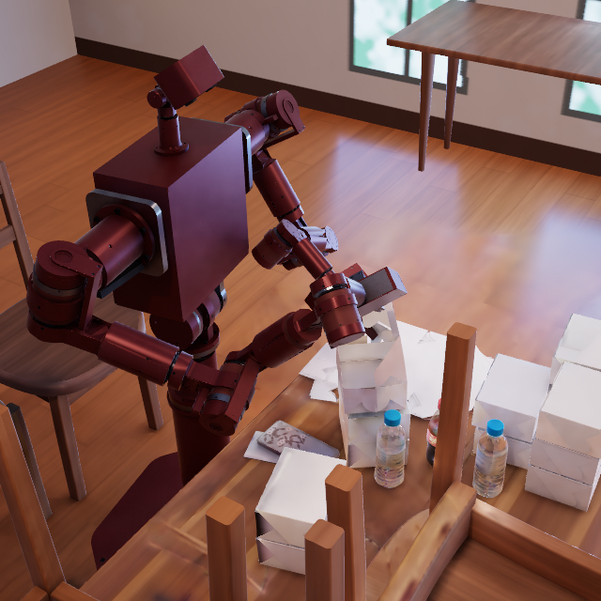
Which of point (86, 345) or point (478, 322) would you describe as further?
point (478, 322)

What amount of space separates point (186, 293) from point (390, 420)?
0.466 meters

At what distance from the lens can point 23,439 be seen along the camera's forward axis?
8.250 feet

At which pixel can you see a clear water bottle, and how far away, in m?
[390,449], 1.699 m

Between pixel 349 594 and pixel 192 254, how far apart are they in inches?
29.63

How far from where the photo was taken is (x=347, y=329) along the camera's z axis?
1351 millimetres

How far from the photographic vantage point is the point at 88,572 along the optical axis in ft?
8.330

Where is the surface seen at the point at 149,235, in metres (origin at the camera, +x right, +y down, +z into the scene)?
(-0.272, -0.118, 1.622)

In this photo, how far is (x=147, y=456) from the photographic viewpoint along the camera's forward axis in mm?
2911

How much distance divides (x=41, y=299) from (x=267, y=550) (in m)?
0.588

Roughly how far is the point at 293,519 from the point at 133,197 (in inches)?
24.95

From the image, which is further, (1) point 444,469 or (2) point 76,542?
(2) point 76,542

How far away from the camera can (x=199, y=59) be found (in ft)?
5.300

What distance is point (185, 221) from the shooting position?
1.695 metres

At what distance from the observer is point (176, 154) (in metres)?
1.715

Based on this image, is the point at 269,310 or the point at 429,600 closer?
the point at 429,600

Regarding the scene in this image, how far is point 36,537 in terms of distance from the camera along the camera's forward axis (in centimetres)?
139.4

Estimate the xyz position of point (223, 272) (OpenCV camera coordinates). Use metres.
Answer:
(-0.162, -0.058, 1.897)
